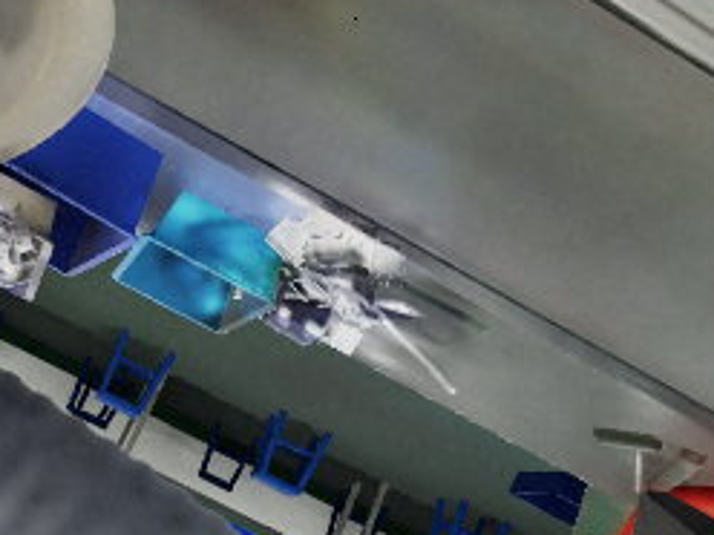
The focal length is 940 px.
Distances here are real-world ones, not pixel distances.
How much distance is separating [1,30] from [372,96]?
0.491 m

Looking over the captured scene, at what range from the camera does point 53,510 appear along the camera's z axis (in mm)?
323

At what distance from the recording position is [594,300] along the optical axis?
3.034ft

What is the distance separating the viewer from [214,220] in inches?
41.90

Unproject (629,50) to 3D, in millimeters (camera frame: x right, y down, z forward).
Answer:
(161, -132, 582)

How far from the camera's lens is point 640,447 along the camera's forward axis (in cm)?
121.8

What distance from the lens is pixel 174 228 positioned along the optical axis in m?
1.038

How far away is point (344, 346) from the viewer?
1.300m

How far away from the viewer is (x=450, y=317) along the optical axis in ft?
3.542

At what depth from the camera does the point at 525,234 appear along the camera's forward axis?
854 millimetres

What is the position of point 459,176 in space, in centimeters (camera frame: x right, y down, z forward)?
(8.3, -7.8, 80.3)

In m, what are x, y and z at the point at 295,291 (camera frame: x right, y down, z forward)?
(-0.078, 0.028, 1.126)

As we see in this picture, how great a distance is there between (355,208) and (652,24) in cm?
43.7

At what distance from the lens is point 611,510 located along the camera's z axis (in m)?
1.964
